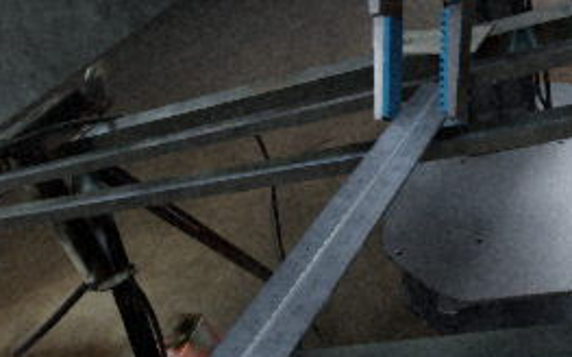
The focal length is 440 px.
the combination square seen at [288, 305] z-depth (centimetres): 14.5
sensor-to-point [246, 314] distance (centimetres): 14.9
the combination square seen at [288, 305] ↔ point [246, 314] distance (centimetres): 1.4
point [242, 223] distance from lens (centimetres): 175.1
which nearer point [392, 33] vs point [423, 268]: point [392, 33]
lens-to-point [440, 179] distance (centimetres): 87.9
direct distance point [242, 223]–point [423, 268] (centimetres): 109.4
